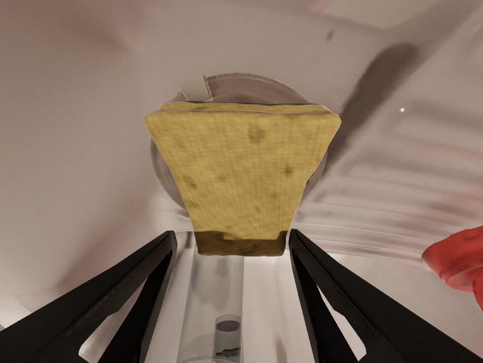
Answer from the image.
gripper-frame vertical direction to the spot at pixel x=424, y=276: Down.
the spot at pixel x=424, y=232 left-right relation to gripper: Right.
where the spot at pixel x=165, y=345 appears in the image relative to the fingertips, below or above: Below.
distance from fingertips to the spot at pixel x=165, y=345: 27 cm.
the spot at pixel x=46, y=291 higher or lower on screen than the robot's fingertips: Lower.
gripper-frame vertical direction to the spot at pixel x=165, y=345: Down.
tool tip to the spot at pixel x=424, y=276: 38 cm.
